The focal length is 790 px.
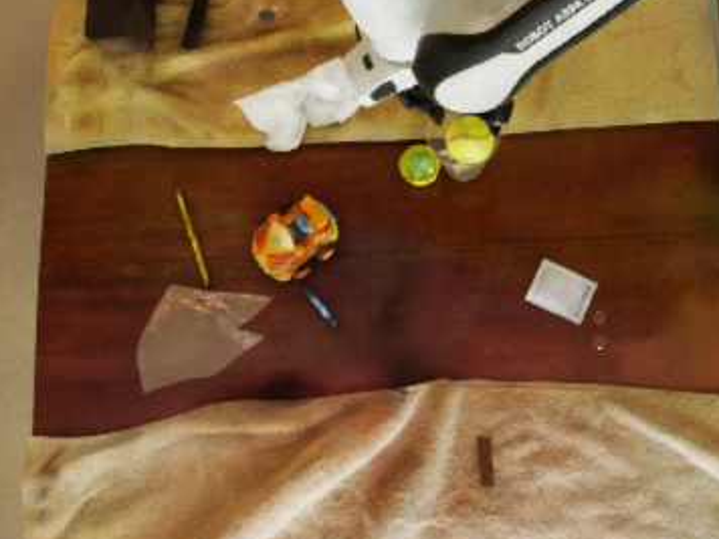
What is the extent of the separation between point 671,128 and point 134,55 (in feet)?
2.713

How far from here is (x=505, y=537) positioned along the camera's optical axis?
3.297 feet

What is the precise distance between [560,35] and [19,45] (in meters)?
1.961

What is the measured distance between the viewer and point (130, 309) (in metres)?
1.153

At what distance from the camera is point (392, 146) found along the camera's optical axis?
1156mm

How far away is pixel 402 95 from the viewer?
0.948 meters

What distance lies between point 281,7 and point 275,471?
69.8cm

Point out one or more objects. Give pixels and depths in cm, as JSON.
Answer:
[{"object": "long dark box", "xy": [118, 33], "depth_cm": 117.9}, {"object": "orange toy car", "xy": [285, 249], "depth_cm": 107.8}, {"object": "white flat packet", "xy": [570, 293], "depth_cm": 106.5}, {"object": "white napkin", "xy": [297, 103], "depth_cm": 114.8}, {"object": "clear plastic bag", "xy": [184, 326], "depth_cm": 108.8}]

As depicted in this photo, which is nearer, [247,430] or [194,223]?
[247,430]

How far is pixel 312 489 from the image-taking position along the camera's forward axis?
40.83 inches

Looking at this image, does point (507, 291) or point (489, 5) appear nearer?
point (489, 5)

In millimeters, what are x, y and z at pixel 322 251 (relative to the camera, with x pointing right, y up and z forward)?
(-52, 26, 1102)

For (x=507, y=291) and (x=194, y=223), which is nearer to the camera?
(x=507, y=291)

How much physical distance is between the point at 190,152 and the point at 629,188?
0.650 m

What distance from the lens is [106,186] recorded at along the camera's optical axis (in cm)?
120.7

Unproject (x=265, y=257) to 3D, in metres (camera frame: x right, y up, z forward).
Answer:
(-0.130, 0.018, 1.090)

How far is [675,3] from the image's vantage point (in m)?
1.130

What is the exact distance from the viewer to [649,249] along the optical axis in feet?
3.502
